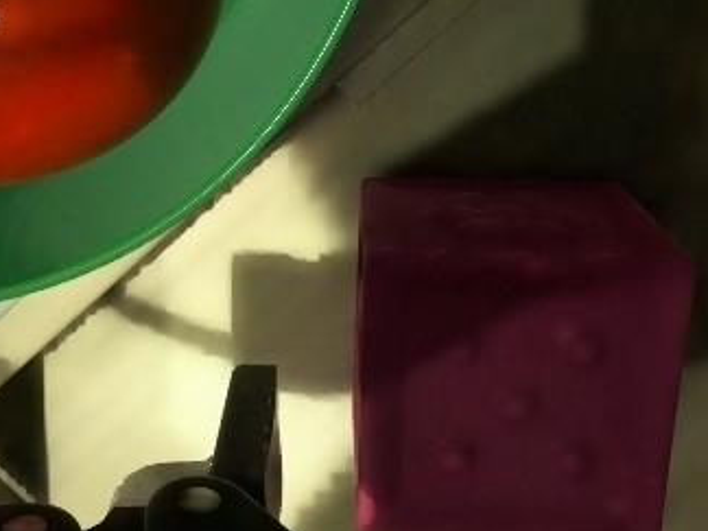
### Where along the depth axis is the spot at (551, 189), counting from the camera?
21.5 centimetres.

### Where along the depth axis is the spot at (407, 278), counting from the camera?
16.9 centimetres.

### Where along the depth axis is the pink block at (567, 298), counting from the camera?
17.3 centimetres.

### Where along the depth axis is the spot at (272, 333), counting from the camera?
22.5 centimetres.

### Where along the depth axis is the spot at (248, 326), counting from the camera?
22.4 centimetres.

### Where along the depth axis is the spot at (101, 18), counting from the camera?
13.5 centimetres.

